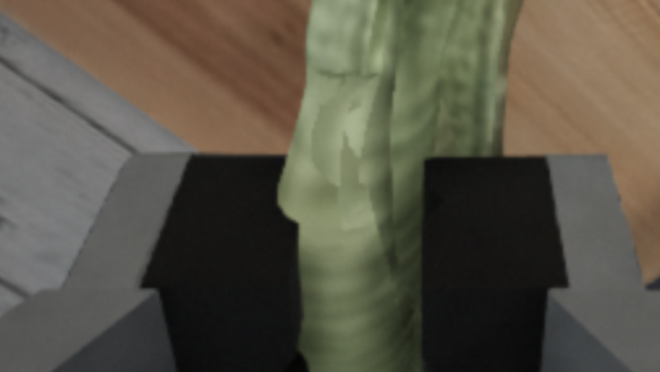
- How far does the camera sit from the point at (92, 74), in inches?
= 8.7
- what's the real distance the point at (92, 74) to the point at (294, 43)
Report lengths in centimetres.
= 4.9
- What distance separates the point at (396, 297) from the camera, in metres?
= 0.069
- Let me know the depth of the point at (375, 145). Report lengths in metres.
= 0.064
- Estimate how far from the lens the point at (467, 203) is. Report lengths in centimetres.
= 6.4
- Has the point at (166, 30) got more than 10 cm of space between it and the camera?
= Yes
